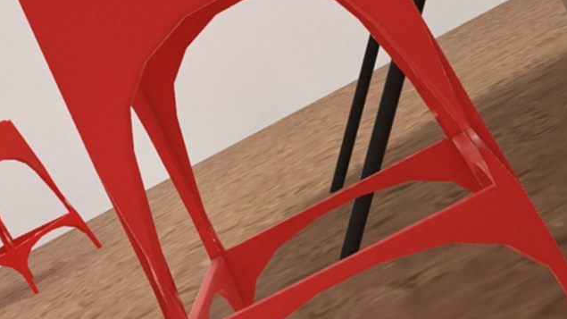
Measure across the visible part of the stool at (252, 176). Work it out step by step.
Actual size ~ 29.1 cm
Endpoints: (126, 234), (460, 82)
Apparent size = sqrt((460 - 126)**2 + (234 - 82)**2) = 367 px
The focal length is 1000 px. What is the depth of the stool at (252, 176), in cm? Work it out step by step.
Distance = focal length * actual size / apparent size = 1000 * 29.1 / 367 = 79.3 cm
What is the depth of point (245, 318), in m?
0.814
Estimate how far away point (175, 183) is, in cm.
107.7
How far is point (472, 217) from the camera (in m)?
0.787
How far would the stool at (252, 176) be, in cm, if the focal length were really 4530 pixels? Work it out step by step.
Distance = focal length * actual size / apparent size = 4530 * 29.1 / 367 = 359.2 cm
